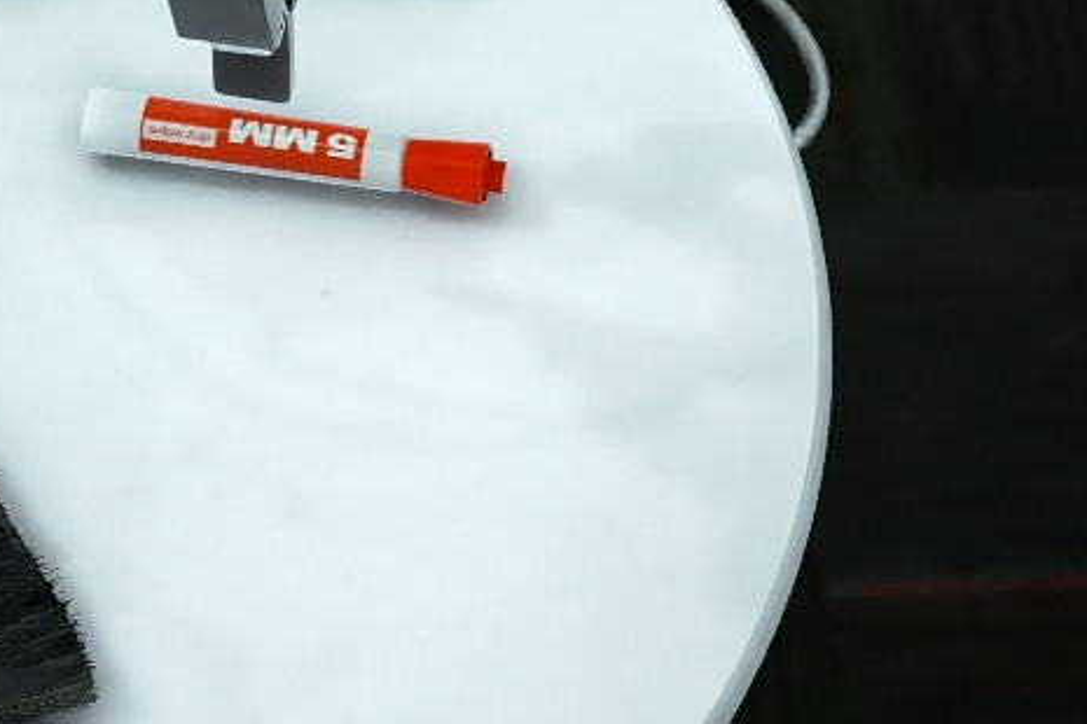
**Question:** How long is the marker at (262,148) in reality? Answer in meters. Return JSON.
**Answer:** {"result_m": 0.09}

